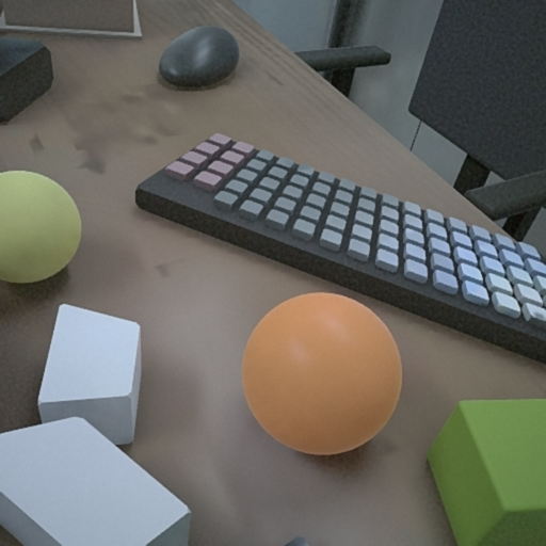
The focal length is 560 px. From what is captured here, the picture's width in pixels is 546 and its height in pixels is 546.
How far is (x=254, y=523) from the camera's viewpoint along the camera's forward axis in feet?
0.838

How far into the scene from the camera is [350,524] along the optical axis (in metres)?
0.262

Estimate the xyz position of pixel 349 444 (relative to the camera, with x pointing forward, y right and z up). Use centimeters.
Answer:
(25.0, 3.4, -7.7)

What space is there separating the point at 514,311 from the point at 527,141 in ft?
2.663

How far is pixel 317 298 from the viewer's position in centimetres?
26.3

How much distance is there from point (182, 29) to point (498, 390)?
571 mm

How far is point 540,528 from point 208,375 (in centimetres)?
17.5

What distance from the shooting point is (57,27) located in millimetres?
623

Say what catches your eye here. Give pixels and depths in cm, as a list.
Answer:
- keyboard (298,214): 40.6 cm
- orange ball (322,389): 23.7 cm
- white block (93,371): 25.5 cm

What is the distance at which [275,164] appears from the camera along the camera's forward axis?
452 mm

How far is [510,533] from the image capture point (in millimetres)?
241

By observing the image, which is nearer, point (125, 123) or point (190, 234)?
point (190, 234)

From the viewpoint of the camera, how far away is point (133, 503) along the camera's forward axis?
20.9cm

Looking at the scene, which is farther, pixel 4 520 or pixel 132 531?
pixel 4 520

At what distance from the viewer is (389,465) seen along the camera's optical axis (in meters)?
0.287

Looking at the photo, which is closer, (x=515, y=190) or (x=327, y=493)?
(x=327, y=493)

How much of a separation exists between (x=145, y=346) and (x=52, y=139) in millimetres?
239

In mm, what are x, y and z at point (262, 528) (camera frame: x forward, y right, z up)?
(254, -5, -116)
